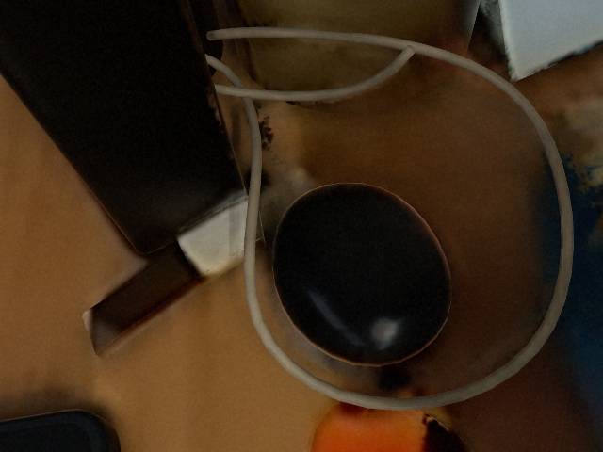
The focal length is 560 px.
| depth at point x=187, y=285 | 18.1 cm |
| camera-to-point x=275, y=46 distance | 19.9 cm |
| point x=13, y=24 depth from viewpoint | 10.8 cm |
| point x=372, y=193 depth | 17.7 cm |
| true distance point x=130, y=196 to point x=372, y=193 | 7.4 cm |
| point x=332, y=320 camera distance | 15.8 cm |
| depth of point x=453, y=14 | 19.1 cm |
